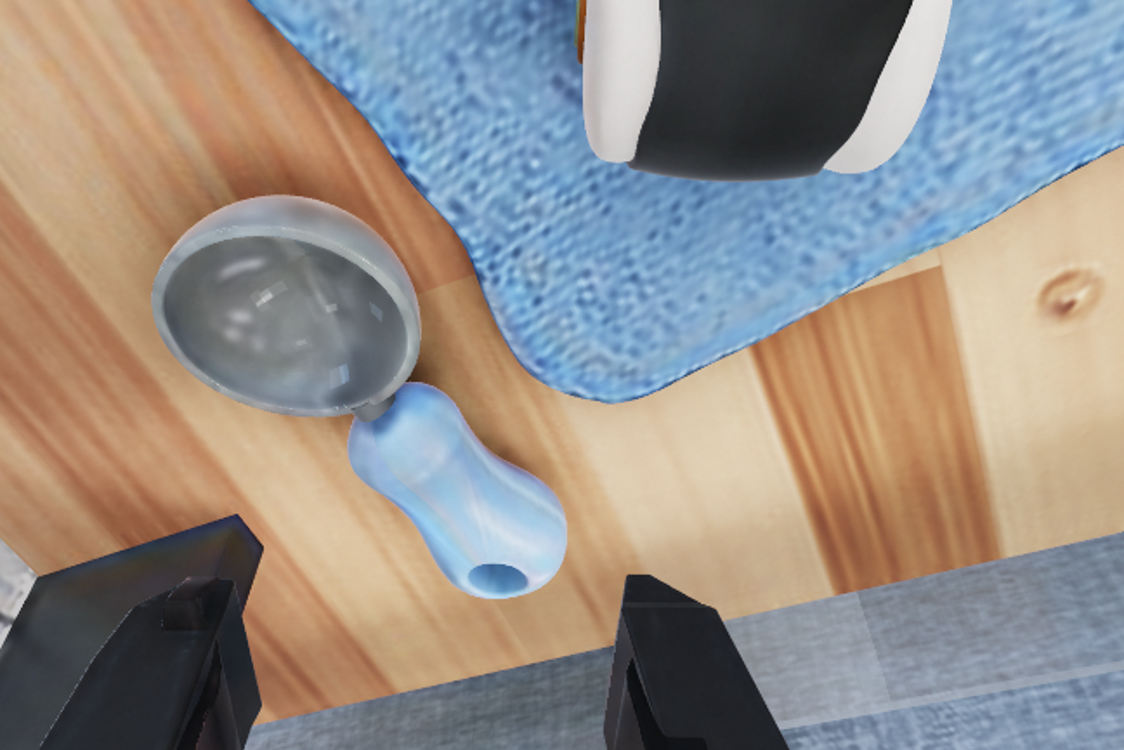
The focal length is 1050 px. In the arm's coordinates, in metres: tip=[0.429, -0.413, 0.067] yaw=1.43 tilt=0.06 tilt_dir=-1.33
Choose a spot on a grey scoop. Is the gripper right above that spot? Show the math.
Grey scoop: at (335, 349)
Going straight down, the gripper lands at: (443, 479)
Gap right in the image ≈ -0.017 m
Gap up in the image ≈ 0.014 m
Image right, in the arm's axes = (cos(yaw), sin(yaw)) = (cos(1.43), sin(1.43)) = (0.140, 0.990)
Image up, in the arm's axes = (-sin(yaw), cos(yaw)) = (-0.990, 0.140)
Move = gap right × image right + gap up × image up = -0.017 × (0.140, 0.990) + 0.014 × (-0.990, 0.140) = (-0.016, -0.015) m
Target = tip + move = (0.429, -0.413) + (-0.016, -0.015) = (0.413, -0.428) m
Distance to move = √((-0.016)² + (-0.015)²) = 0.022 m
Lined up (within 0.02 m)? 0.022 ≥ 0.02, so no
